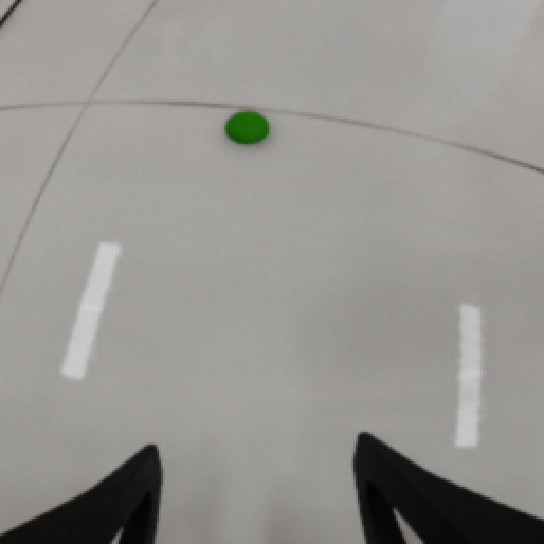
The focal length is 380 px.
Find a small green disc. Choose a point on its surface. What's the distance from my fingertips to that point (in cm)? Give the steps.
Where the fingertips would meet: at (257, 457), depth ≈ 10.8 cm
Small green disc: at (246, 132), depth ≈ 23.9 cm
Ahead = object depth − fingertip depth = 23.9 − 10.8 = 13.1 cm
Right of the fingertips ≈ -0.1 cm
Down from the fingertips ≈ -15.1 cm
Distance = √(ahead² + right² + down²) = √(13.1² + (-0.1)² + (-15.1)²) = 20.0 cm
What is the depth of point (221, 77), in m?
0.27
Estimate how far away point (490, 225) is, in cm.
21.7
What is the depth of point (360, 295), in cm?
20.2
